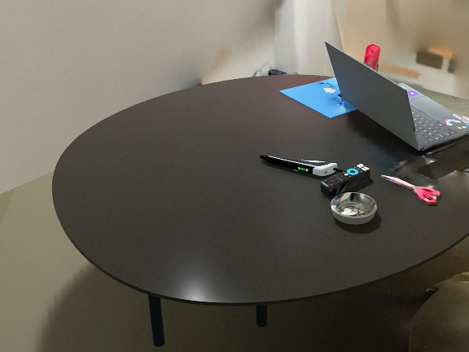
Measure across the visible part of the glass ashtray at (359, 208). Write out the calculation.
True size ≈ 10.1 cm
Edge pixels: (331, 208), (376, 208)
Apparent size = 376 - 331 = 45 px
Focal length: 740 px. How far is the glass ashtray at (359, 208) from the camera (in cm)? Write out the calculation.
Distance = focal length × true size / apparent size = 740 × 10.1 / 45 = 166.1 cm
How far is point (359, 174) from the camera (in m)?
1.750
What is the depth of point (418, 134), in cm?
194.4
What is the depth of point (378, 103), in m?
1.922
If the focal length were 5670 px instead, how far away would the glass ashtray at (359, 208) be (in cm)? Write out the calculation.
Distance = focal length × true size / apparent size = 5670 × 10.1 / 45 = 1272.6 cm
